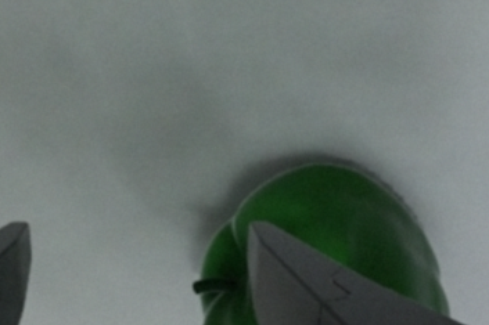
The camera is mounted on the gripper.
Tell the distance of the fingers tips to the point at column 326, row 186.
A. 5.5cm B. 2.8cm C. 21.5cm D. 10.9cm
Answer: D
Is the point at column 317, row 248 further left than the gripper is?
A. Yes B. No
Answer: B
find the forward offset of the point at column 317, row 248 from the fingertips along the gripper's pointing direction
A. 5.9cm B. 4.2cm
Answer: A
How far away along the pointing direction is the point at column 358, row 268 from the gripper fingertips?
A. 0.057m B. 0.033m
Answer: A
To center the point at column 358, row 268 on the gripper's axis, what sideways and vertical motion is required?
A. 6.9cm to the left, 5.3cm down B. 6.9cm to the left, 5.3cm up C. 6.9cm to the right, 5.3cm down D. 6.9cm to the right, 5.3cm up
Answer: C
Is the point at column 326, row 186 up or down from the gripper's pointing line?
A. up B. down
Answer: B
